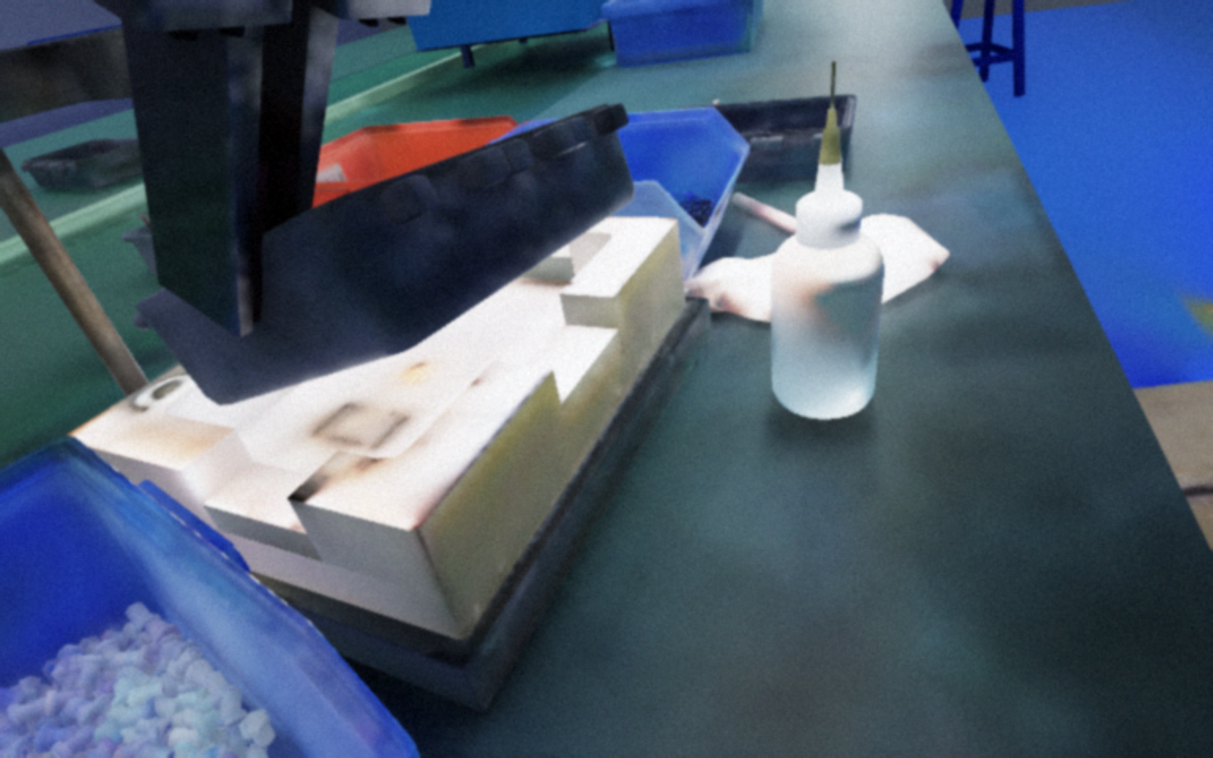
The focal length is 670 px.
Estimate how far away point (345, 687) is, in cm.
11.9
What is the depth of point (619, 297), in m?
0.228
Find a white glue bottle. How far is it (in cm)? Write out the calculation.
Position in the image: (817, 307)
Edge pixels: (770, 325), (879, 325)
Span in pixels = 879 - 770 = 109 px
Actual span ~ 3.6 cm
Distance = focal length * actual span / span in pixels = 670 * 3.6 / 109 = 22.1 cm
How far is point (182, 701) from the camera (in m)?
0.168
